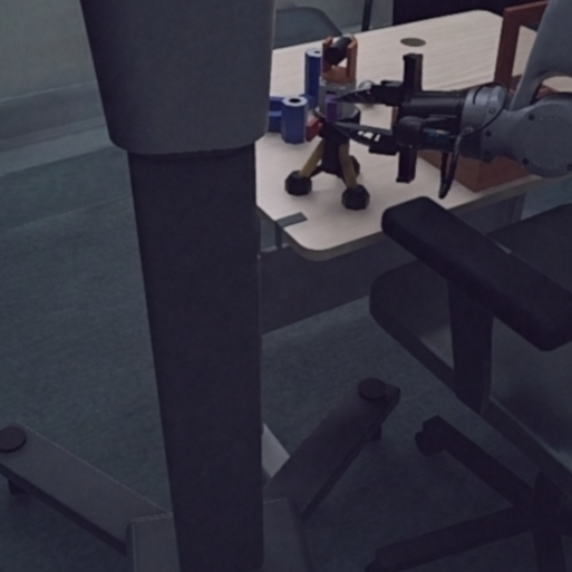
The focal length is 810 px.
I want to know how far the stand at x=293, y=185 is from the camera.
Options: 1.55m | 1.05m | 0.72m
1.05m

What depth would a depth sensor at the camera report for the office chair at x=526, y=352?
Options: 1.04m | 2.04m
1.04m

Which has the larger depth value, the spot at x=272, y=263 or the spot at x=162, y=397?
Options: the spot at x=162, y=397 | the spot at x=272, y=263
the spot at x=272, y=263

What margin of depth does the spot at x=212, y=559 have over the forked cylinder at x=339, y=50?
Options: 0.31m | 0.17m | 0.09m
0.17m

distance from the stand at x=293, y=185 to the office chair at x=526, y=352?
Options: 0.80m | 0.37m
0.37m

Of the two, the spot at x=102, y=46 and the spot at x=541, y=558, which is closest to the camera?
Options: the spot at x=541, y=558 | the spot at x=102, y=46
the spot at x=102, y=46

